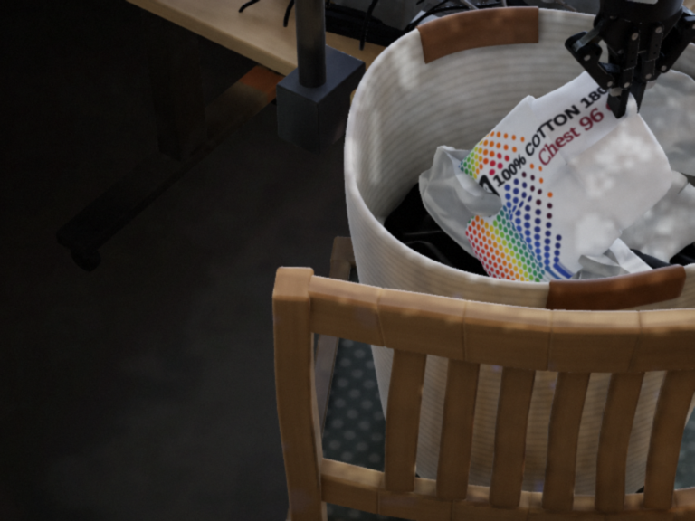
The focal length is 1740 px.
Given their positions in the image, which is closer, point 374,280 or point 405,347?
point 405,347

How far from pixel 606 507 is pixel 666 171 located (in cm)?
32.1

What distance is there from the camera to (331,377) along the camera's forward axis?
6.387ft

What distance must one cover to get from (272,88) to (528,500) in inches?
65.07

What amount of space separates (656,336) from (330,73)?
76.7cm

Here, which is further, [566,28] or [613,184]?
[566,28]

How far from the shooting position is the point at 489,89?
1.836 meters

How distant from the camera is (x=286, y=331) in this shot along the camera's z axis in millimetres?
1480

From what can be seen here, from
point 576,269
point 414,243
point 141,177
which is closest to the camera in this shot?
point 576,269

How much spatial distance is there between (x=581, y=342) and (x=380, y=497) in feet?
1.136

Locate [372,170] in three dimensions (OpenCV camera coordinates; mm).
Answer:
(25, -92, 1771)

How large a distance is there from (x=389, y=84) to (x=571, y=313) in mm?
441

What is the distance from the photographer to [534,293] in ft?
5.007

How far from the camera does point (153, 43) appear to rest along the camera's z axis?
9.437 ft

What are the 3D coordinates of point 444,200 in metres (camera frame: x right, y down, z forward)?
(0.097, -0.060, 1.725)

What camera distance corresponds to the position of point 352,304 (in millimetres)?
1432

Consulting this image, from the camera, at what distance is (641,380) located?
1.464 m

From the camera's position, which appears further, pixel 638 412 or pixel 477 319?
pixel 638 412

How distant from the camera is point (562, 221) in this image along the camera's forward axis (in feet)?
5.334

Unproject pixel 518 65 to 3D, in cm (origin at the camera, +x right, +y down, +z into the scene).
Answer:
(17.9, -20.5, 182.3)

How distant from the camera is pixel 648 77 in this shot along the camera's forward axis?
5.175 feet

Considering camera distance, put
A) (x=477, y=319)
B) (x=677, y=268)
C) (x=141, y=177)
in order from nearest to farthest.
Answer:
(x=477, y=319)
(x=677, y=268)
(x=141, y=177)

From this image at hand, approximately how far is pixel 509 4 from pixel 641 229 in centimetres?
51.5
